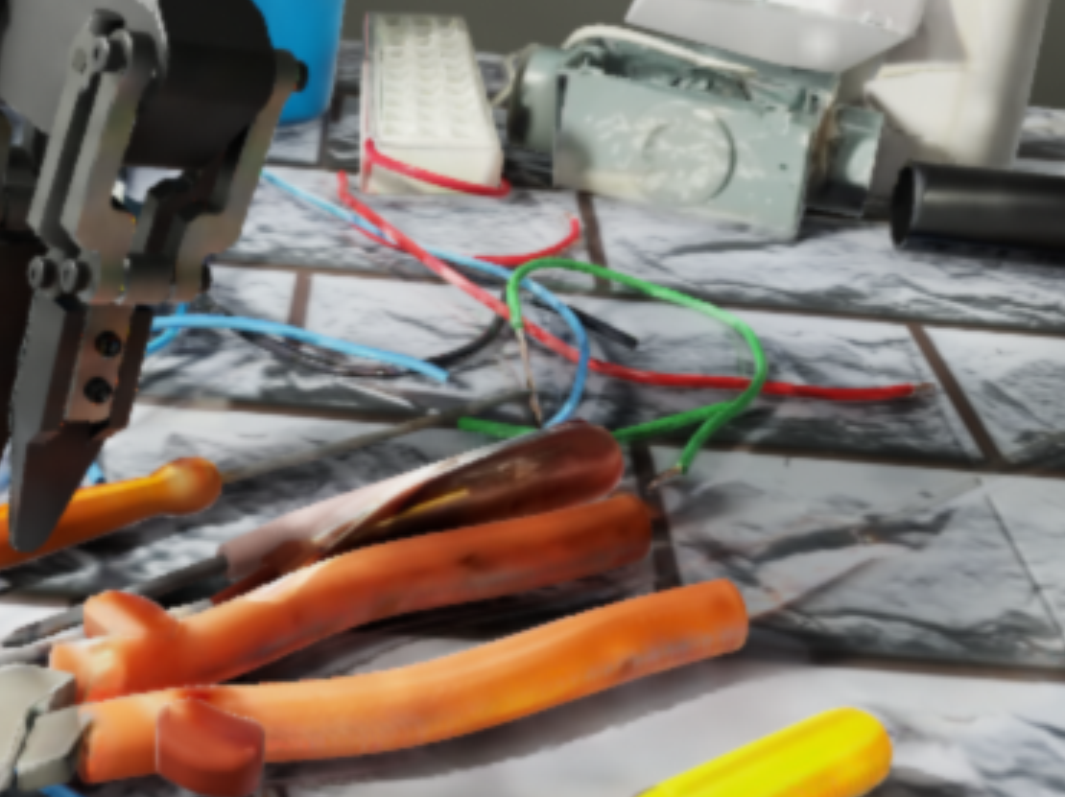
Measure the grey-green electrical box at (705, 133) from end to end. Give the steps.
True span: about 13.4 cm
Edges: (511, 92), (872, 169)
Span in the image = sqrt((872 - 511)^2 + (169 - 92)^2) = 369 px
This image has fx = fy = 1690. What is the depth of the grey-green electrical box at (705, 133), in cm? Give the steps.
Distance from the camera = focal length * true span / span in the image = 1690 * 13.4 / 369 = 61.4 cm
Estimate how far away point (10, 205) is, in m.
0.36
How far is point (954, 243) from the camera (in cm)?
58.7
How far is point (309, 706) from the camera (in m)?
0.32
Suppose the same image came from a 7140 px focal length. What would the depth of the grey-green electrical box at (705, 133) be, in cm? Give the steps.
Distance from the camera = focal length * true span / span in the image = 7140 * 13.4 / 369 = 259.3 cm
